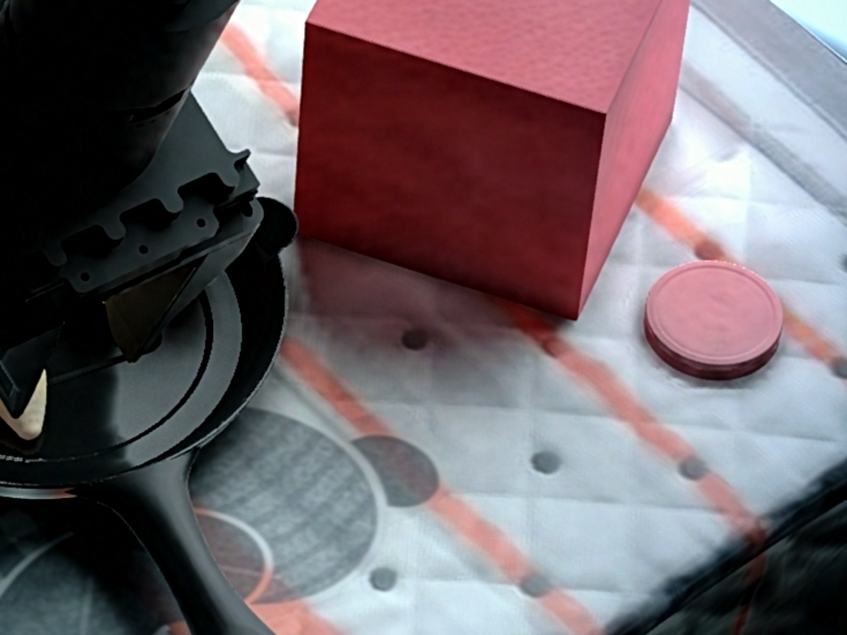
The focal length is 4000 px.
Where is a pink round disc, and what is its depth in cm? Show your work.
Pixel: (678, 333)
Edges: (645, 307), (781, 334)
Span in the image = sqrt((781 - 645)^2 + (334 - 307)^2) = 139 px
Actual span ≈ 4.5 cm
Distance from the camera = focal length * actual span / span in the image = 4000 * 4.5 / 139 = 129.5 cm
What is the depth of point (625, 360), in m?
1.30
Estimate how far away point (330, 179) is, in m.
1.30
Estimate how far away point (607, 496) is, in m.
1.26
